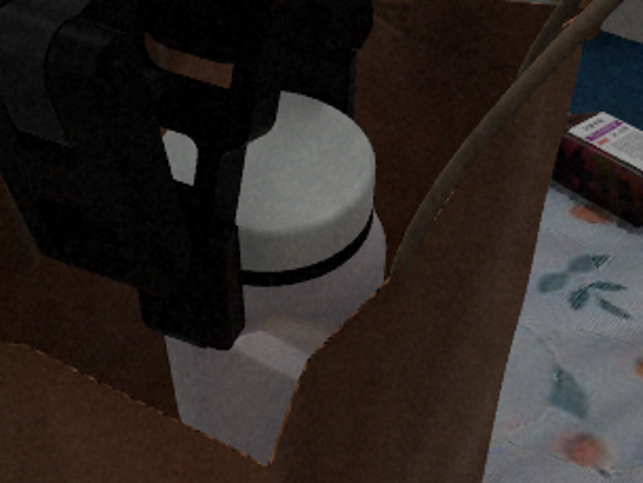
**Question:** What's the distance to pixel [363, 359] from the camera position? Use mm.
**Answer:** Somewhere near 200 mm.

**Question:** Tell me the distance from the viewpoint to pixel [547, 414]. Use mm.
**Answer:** 510 mm, roughly.

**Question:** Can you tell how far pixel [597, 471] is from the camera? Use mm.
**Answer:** About 479 mm.

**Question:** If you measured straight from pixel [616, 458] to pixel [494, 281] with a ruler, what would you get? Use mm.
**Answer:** Roughly 227 mm.

